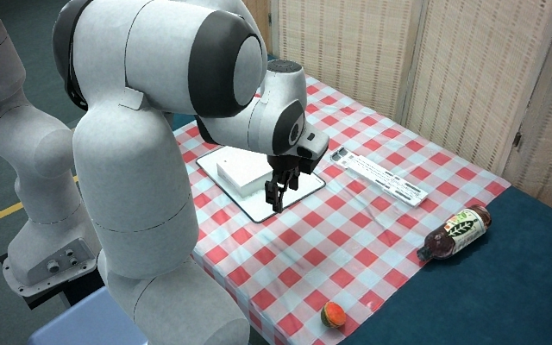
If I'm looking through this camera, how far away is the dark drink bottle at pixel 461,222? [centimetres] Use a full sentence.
The dark drink bottle at pixel 461,222 sits about 112.6 centimeters away.
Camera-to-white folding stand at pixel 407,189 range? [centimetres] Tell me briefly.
Looks like 128.6 centimeters.
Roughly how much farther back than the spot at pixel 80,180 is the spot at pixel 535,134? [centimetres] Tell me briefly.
76.9 centimeters more distance.
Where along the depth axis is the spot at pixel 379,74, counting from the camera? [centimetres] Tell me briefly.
174.0 centimeters from the camera.
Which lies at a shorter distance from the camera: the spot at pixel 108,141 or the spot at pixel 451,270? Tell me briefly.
That's the spot at pixel 108,141.
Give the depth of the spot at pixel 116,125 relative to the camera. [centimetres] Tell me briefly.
About 46.0 centimeters from the camera.
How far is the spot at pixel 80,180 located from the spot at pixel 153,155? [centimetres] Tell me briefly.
Around 7.9 centimeters.
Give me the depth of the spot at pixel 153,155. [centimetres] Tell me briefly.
It's about 47.0 centimeters away.
